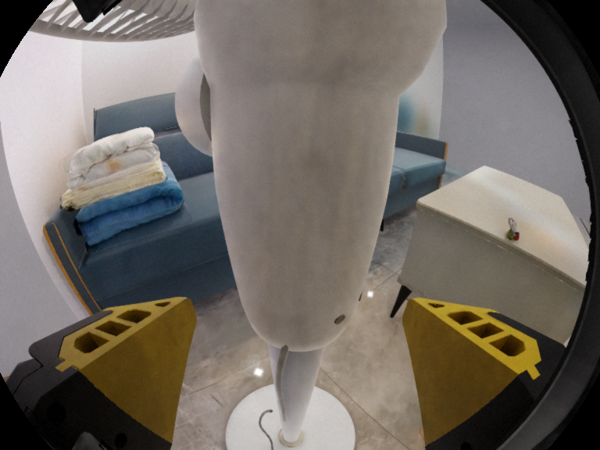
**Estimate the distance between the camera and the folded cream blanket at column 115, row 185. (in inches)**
19.8

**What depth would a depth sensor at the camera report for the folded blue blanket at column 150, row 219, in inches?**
23.4

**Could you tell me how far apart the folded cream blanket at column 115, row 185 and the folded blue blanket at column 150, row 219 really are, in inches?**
6.0

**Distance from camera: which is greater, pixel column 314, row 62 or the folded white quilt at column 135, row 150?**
folded white quilt at column 135, row 150

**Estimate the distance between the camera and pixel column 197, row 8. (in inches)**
1.5

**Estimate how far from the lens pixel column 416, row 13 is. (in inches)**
1.1

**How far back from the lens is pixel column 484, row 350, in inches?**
1.6

